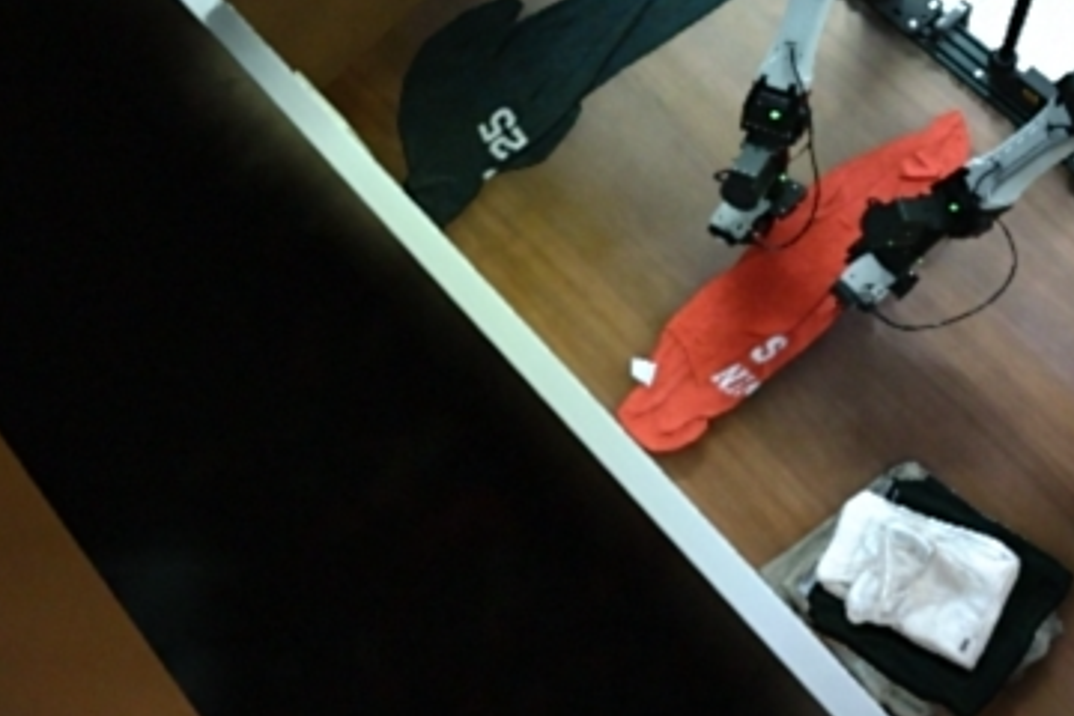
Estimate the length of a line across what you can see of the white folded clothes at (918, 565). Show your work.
Actual span ≈ 16.2 cm
Endpoints: (893, 628), (936, 522)
Span in the image = √((936 − 893)² + (628 − 522)²) = 114 px
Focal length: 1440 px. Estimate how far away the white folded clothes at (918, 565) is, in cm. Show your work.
Depth = focal length × actual span / span in the image = 1440 × 16.2 / 114 = 204.6 cm
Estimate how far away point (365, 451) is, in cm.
314.1
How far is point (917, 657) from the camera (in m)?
1.964
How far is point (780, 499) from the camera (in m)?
2.120
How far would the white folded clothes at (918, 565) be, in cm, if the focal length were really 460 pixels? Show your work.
Depth = focal length × actual span / span in the image = 460 × 16.2 / 114 = 65.4 cm
